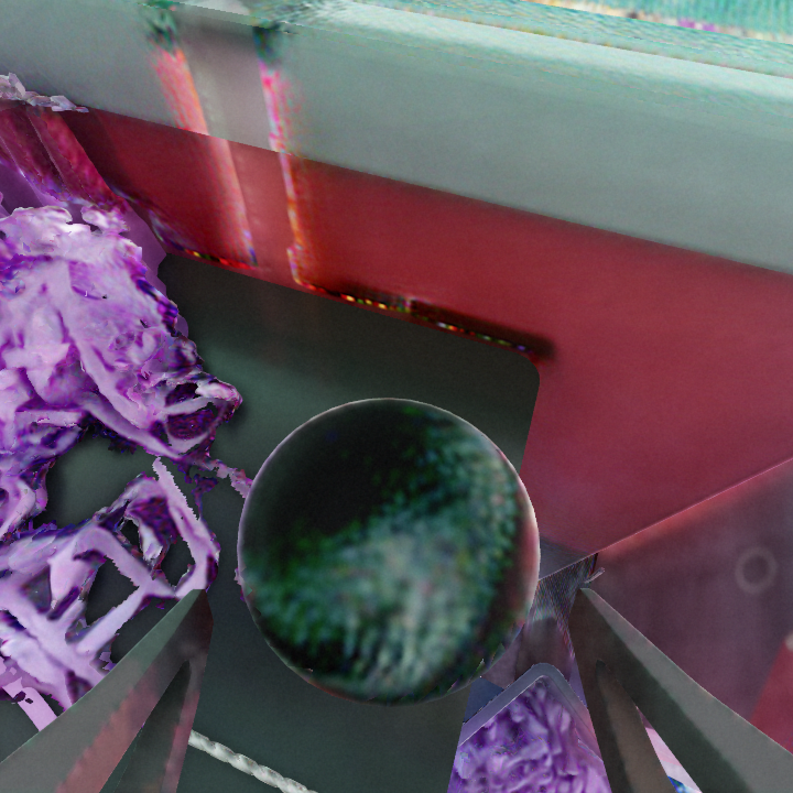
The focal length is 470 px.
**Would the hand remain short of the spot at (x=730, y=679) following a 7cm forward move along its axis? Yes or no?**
yes

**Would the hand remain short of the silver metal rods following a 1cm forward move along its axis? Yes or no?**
yes

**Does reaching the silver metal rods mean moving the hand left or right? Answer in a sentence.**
To reach the silver metal rods, the hand has to go left.

